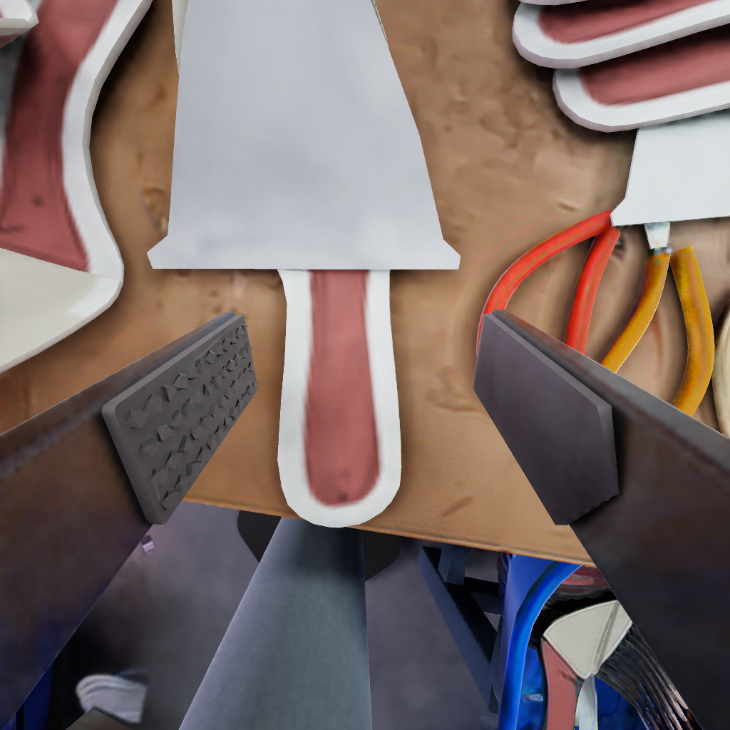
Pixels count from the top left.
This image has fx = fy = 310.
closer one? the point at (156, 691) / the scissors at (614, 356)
the scissors at (614, 356)

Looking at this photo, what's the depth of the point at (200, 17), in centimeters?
about 9.9 cm

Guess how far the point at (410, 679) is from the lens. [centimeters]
about 86.0 cm

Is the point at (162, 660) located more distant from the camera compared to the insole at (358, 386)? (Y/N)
Y

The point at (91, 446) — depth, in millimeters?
about 43 mm

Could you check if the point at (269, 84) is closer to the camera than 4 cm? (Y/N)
N

